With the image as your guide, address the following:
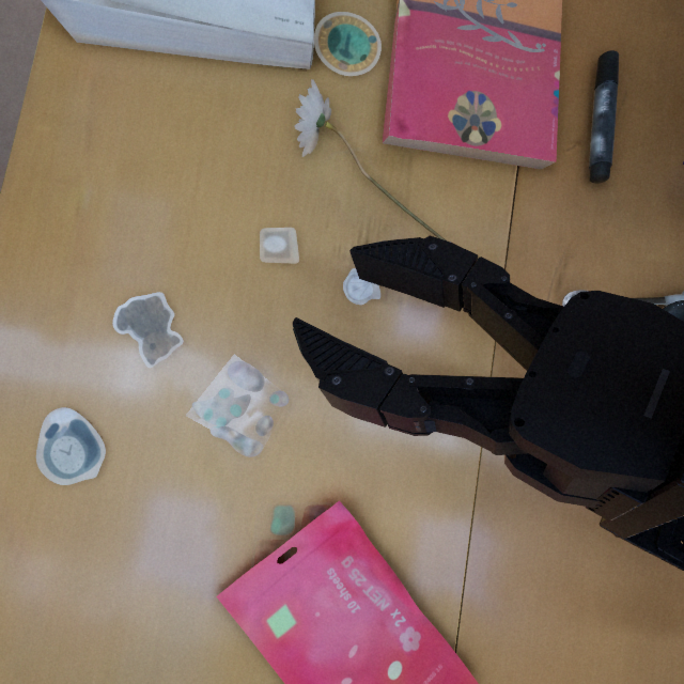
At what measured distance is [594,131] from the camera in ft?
1.315

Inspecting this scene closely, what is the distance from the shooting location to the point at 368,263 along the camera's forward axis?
0.256 metres

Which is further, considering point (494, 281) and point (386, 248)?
point (386, 248)

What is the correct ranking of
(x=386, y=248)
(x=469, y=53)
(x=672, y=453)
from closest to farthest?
(x=672, y=453), (x=386, y=248), (x=469, y=53)

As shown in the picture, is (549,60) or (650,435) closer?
(650,435)

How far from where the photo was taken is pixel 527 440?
0.508ft

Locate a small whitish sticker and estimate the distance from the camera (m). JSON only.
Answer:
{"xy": [280, 249], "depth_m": 0.359}

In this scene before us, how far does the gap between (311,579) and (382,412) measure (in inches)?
8.57

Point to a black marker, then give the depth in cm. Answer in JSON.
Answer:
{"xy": [599, 171], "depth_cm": 39.3}

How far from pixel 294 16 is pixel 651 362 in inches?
14.74

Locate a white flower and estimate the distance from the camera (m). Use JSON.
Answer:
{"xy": [314, 119], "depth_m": 0.348}

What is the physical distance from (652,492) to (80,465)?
0.371 m

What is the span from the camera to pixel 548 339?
6.86 inches

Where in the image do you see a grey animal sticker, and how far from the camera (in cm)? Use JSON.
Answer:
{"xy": [142, 327], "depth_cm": 33.8}

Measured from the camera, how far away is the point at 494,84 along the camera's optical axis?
380mm

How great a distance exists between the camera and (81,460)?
1.066 feet

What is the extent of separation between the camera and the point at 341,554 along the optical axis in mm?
336

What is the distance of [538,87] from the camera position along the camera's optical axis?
387 mm

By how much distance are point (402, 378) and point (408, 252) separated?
86 mm

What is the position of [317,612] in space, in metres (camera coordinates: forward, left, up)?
(0.332, 0.020, -0.222)

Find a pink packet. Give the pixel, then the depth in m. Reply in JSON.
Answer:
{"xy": [297, 622], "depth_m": 0.331}

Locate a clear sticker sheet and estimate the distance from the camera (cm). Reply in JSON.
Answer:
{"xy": [257, 403], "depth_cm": 34.8}

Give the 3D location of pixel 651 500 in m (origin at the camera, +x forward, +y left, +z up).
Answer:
(0.150, -0.115, -0.059)
